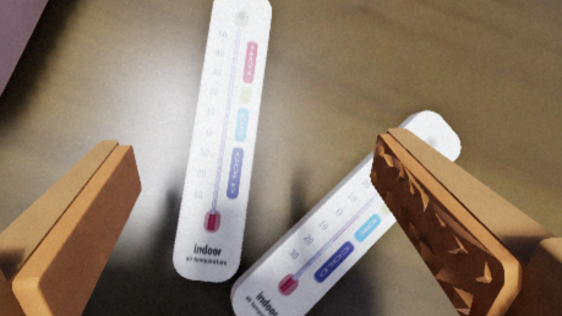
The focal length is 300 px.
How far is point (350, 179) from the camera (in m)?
0.150
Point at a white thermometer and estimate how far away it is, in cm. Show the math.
Position in the image: (214, 194)
Opposite edges: (192, 131), (255, 140)
Size in pixels = sqrt((255 - 192)**2 + (140 - 131)**2) = 64 px
True size ~ 3.1 cm
Depth = focal length * true size / size in pixels = 300 * 3.1 / 64 = 14.5 cm
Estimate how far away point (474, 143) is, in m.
0.170
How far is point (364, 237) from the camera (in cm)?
14.7
